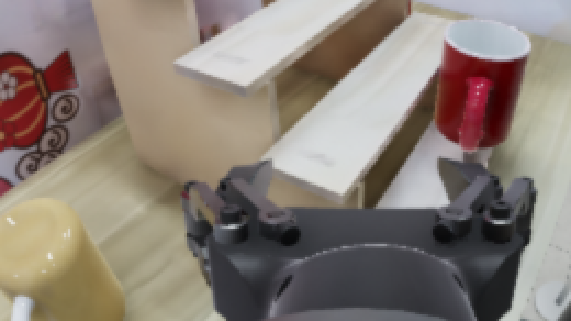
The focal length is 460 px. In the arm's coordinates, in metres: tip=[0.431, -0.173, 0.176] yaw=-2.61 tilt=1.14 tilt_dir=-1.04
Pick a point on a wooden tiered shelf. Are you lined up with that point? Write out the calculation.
Wooden tiered shelf: pixel (315, 29)
Going straight down, the gripper lands at: (351, 308)
Offset right in the image ≈ -0.027 m
Offset up in the image ≈ 0.134 m
Image right, in the arm's axes = (cos(yaw), sin(yaw)) = (cos(-2.61), sin(-2.61)) = (-0.862, -0.507)
Image up, in the arm's axes = (-sin(yaw), cos(yaw)) = (0.507, -0.862)
Move = offset right × image right + offset up × image up = -0.027 × (-0.862, -0.507) + 0.134 × (0.507, -0.862) = (0.091, -0.102) m
Goal = tip + move = (0.431, -0.173) + (0.091, -0.102) = (0.522, -0.275) m
Distance to move = √(0.091² + (-0.102)²) = 0.137 m
Lined up (within 0.02 m)? 0.137 ≥ 0.02, so no
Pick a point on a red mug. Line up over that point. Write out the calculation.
Red mug: pixel (493, 93)
Going straight down, the gripper lands at: (351, 308)
Offset right in the image ≈ 0.121 m
Offset up in the image ≈ 0.131 m
Image right, in the arm's axes = (cos(yaw), sin(yaw)) = (cos(-2.61), sin(-2.61)) = (-0.862, -0.507)
Image up, in the arm's axes = (-sin(yaw), cos(yaw)) = (0.507, -0.862)
Move = offset right × image right + offset up × image up = 0.121 × (-0.862, -0.507) + 0.131 × (0.507, -0.862) = (-0.038, -0.174) m
Goal = tip + move = (0.431, -0.173) + (-0.038, -0.174) = (0.393, -0.347) m
Distance to move = √((-0.038)² + (-0.174)²) = 0.178 m
Lined up before the move (within 0.02 m)? 0.178 ≥ 0.02, so no
